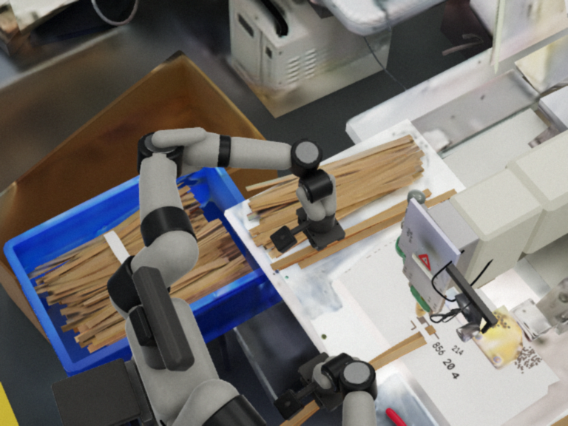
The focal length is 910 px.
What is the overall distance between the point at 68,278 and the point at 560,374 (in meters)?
1.21

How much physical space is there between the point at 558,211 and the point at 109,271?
1.17 m

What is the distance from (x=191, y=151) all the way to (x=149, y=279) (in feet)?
1.35

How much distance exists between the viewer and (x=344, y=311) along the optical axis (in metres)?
1.95

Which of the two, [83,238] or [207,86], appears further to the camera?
[207,86]

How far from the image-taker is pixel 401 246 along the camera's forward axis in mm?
1754

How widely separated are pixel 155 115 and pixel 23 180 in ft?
1.81

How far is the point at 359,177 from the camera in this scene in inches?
82.84

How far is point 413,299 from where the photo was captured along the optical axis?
1963 millimetres

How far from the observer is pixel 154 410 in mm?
1465

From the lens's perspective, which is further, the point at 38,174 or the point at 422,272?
the point at 38,174

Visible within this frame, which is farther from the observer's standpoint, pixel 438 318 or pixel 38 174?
pixel 38 174

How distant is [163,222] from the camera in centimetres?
154.3

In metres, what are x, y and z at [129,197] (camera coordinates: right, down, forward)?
(-0.410, -0.040, 2.400)

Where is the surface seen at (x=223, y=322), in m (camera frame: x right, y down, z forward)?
(-0.159, 0.289, 2.388)

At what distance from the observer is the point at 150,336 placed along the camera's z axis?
1359 millimetres

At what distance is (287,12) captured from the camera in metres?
3.14
